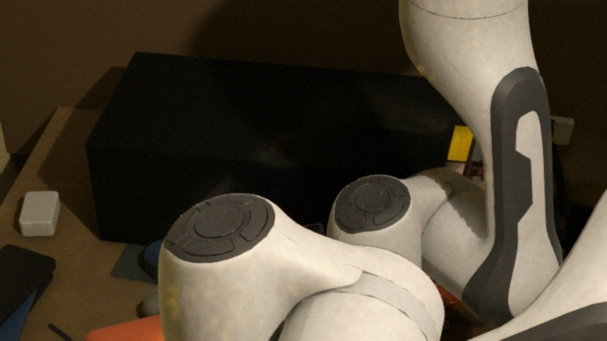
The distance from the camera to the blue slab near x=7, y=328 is one hundred eighty-three centimetres.
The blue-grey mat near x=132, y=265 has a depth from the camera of one hundred ninety-three centimetres.
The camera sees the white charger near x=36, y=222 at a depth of one hundred ninety-seven centimetres.
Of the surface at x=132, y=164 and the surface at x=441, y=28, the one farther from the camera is the surface at x=132, y=164.
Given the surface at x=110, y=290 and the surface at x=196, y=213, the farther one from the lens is the surface at x=110, y=290.
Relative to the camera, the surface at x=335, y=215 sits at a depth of one hundred fifty-two centimetres.
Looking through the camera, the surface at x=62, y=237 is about one hundred ninety-eight centimetres away.
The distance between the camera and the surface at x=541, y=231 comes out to one hundred fifty centimetres.
